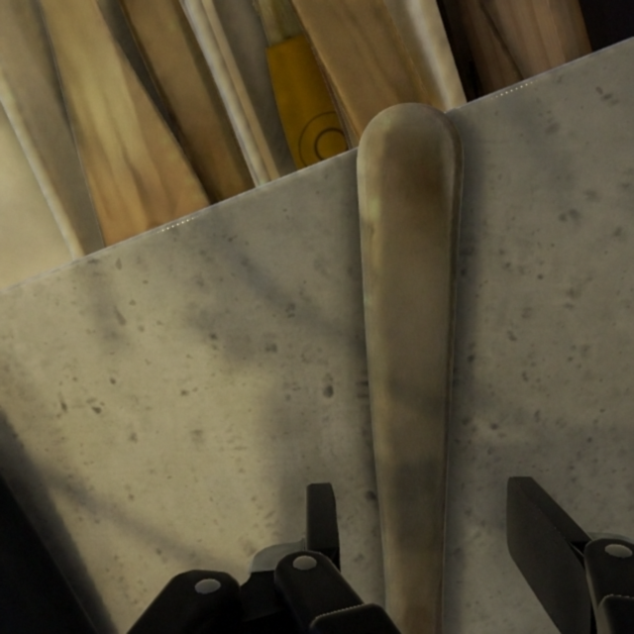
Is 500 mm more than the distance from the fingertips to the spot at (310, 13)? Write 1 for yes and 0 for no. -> 1
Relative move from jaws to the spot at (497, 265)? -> right: 25 mm, up: 69 mm, forward: 15 mm
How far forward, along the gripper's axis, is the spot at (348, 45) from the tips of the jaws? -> 122 mm
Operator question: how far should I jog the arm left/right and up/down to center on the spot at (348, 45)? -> left: 11 mm, up: 165 mm
